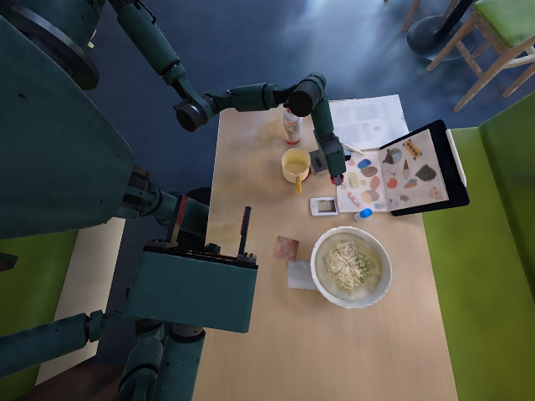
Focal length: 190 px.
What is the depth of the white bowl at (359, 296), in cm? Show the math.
Actual span ≈ 21.0 cm
Opposite edges: (322, 295), (377, 240)
Apparent span = √((377 − 322)² + (295 − 240)²) = 78 px
Distance from the camera = focal length × actual span ÷ apparent span = 190 × 21.0 ÷ 78 = 51.2 cm
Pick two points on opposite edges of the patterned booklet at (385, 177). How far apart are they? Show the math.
Actual span ≈ 21.8 cm
Opposite edges: (378, 151), (394, 210)
Apparent span = √((394 − 378)² + (210 − 151)²) = 61 px
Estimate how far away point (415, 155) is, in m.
0.571
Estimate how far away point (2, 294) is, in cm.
103.6
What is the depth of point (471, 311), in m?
0.747
